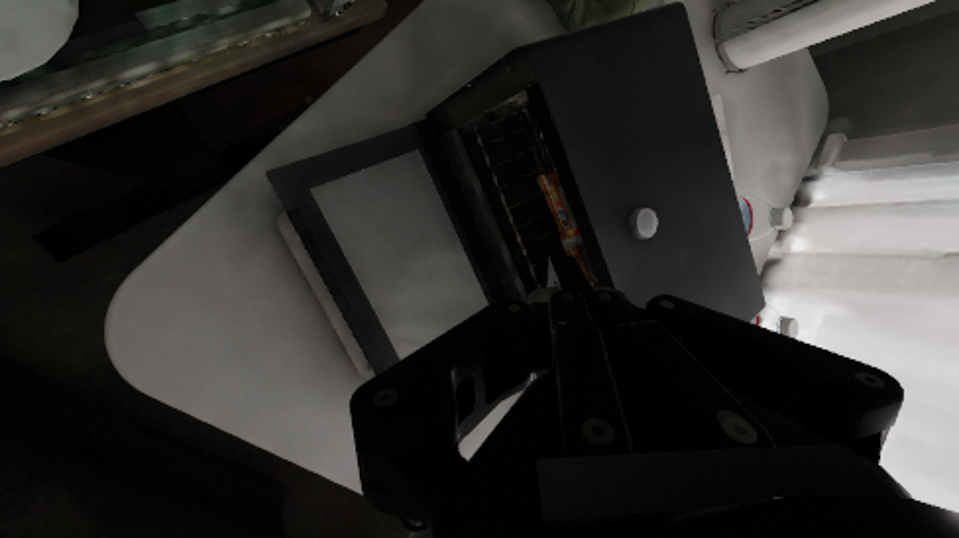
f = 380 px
the point at 107,46 lateral offset from jaws: Left by 33.1 centimetres.
planar end effector move to the point at 18,103: Left by 36.5 centimetres, up by 7.3 centimetres.
fingertip plane to the point at 18,103: 15.1 centimetres.
the point at 107,46 depth along approach from fingertips: 19.4 centimetres.
wrist image vertical delta from the gripper's centerline to the point at 107,46: Up by 11.6 centimetres.
